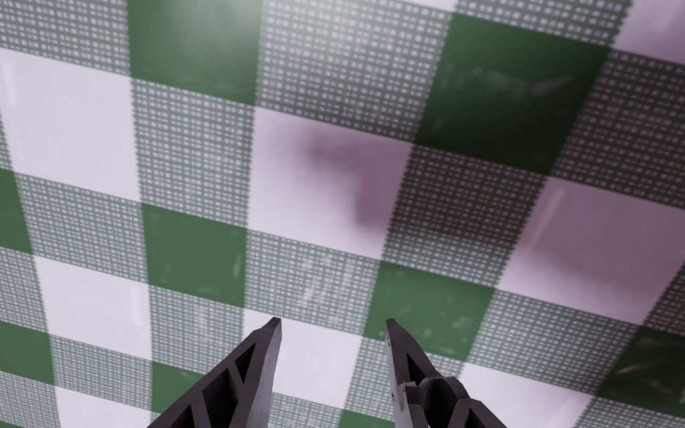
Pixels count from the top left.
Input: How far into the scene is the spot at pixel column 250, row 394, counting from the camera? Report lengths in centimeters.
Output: 8.3cm from the camera.
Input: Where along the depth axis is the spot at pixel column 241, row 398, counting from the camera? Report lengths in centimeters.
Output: About 8.2cm from the camera.
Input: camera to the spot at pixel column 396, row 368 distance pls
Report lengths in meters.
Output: Looks like 0.094m.
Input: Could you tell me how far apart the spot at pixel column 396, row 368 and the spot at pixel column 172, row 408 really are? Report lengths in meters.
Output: Roughly 0.036m in a straight line.
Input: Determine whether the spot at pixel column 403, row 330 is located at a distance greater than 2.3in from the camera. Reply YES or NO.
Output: YES
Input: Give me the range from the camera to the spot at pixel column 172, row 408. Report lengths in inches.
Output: Roughly 3.1in from the viewpoint.
